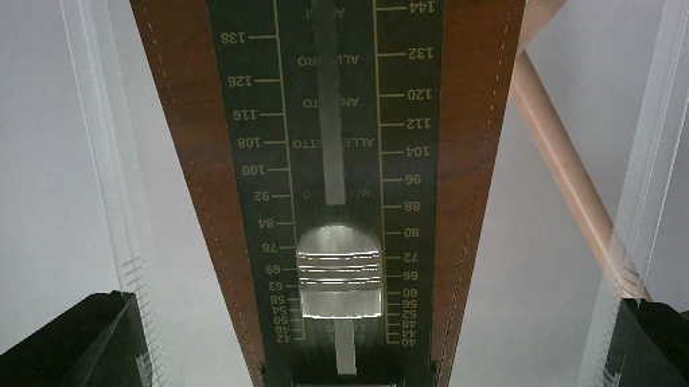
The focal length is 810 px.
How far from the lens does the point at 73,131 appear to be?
2.608 ft

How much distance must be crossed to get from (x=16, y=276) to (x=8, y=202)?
81 millimetres

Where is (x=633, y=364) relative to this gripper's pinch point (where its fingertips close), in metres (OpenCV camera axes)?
(0.028, 0.002, -0.010)

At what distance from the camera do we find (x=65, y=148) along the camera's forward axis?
802mm

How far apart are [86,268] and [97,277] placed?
0.01 metres

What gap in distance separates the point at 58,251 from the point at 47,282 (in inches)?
1.53

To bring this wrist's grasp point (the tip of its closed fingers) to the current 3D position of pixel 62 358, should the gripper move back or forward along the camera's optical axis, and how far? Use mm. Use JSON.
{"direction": "back", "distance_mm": 22}

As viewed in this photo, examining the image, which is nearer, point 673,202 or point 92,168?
point 673,202

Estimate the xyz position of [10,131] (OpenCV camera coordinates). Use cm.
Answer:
(-33.3, -6.2, 80.9)

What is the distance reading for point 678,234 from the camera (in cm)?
70.6

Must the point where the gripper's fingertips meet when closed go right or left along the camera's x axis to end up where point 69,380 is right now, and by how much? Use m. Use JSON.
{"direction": "left", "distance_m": 0.029}

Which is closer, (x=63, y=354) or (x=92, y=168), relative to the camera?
(x=63, y=354)

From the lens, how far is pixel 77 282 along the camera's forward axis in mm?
840

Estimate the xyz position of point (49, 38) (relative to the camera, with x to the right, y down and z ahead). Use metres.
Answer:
(-0.281, -0.148, 0.774)

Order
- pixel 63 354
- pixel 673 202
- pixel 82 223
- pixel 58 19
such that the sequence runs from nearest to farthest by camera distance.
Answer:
1. pixel 63 354
2. pixel 673 202
3. pixel 58 19
4. pixel 82 223

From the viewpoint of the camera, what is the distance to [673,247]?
0.71m

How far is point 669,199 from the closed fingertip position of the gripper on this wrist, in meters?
0.66

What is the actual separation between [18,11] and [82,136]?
0.13 metres

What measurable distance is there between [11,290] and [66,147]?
17.8 cm

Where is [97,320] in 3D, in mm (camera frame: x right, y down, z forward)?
(-26, 14, 87)

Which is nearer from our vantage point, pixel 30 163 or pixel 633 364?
pixel 633 364

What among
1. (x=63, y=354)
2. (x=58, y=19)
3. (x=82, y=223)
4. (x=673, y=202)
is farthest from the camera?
(x=82, y=223)

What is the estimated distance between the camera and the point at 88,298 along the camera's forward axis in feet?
0.31

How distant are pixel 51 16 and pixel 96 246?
0.753 ft

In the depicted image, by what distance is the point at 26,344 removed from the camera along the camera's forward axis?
0.08 m

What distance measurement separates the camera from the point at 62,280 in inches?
33.20

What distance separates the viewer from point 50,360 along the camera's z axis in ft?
0.25
